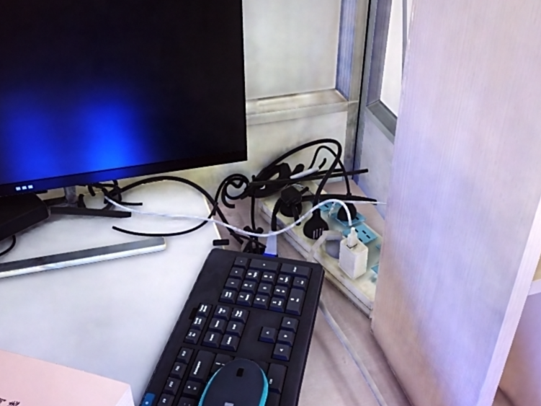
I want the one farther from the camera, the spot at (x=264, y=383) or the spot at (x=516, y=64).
the spot at (x=264, y=383)
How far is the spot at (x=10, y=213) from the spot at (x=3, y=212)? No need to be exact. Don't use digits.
one centimetre
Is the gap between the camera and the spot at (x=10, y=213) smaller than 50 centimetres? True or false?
false
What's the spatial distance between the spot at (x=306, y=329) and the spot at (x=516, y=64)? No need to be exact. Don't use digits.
thirty-eight centimetres
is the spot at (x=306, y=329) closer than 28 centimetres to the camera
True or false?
false
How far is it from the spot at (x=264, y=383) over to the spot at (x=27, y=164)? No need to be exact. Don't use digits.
thirty-eight centimetres
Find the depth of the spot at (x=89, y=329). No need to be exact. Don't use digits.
seventy centimetres
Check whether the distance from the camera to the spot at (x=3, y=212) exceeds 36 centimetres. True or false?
true
